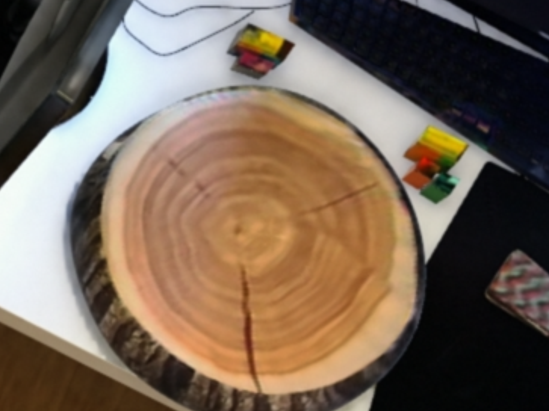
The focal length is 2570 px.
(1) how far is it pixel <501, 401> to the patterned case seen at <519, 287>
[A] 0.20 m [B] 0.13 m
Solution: [B]
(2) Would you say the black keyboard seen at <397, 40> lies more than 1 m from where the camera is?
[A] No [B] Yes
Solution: [B]
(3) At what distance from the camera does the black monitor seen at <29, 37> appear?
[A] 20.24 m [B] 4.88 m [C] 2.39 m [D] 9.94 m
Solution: [C]
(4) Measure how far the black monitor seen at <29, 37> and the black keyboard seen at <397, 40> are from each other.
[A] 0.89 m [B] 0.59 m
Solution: [B]
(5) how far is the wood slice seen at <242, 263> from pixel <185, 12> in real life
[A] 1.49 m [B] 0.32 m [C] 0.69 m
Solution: [B]
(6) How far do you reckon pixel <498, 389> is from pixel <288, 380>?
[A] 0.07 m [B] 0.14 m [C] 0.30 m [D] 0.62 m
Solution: [C]
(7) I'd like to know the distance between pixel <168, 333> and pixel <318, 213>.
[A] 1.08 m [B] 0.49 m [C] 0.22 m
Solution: [C]
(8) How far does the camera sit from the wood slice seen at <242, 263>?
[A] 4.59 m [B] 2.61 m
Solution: [B]
